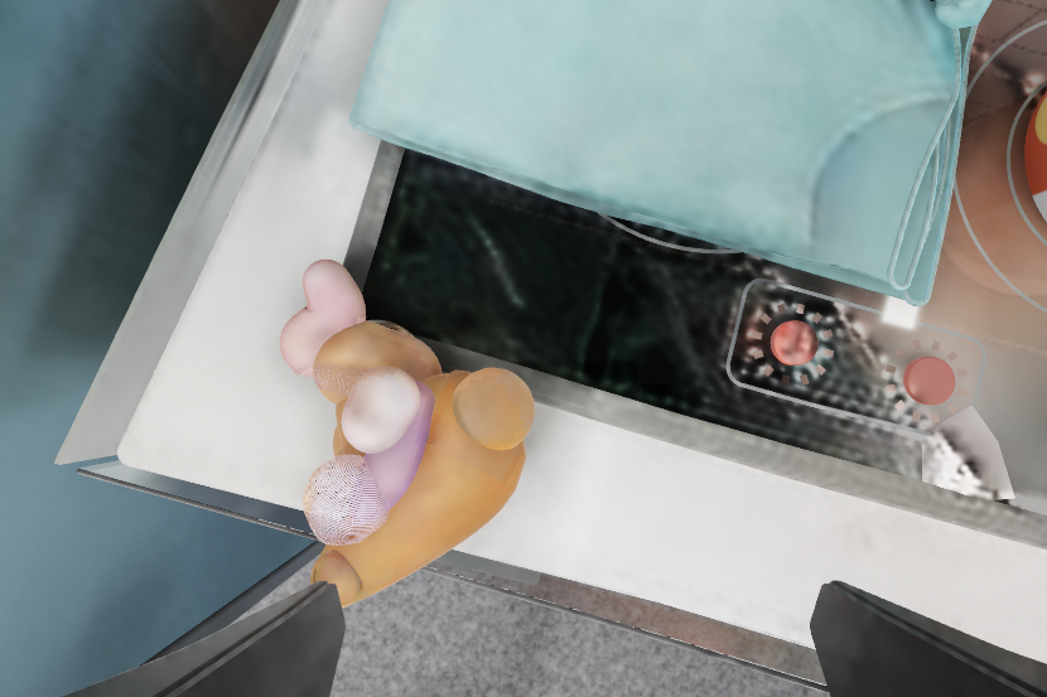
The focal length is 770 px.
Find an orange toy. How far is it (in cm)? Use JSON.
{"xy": [426, 475], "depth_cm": 17.3}
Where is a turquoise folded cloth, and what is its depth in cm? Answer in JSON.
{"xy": [782, 35], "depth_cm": 19.8}
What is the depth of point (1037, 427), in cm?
20.5
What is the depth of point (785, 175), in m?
0.20
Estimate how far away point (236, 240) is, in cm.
21.3
